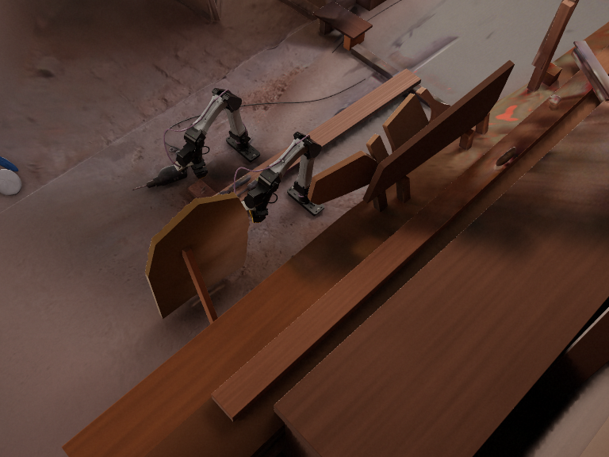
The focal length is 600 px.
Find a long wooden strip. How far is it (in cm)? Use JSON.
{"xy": [369, 101], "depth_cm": 319.3}
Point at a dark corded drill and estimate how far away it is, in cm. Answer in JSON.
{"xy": [166, 174], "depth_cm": 290.8}
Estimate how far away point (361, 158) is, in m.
2.119
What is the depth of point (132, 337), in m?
2.500
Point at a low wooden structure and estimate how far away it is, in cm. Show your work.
Position in the image: (338, 17)
Endpoints: (316, 10), (363, 39)
Size in pixels = sqrt((363 - 316)^2 + (39 - 10)^2) = 55 px
Actual size ≈ 32.8 cm
Depth = focal length * actual size / size in pixels = 600 * 32.8 / 55 = 357.8 cm
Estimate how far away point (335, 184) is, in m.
2.160
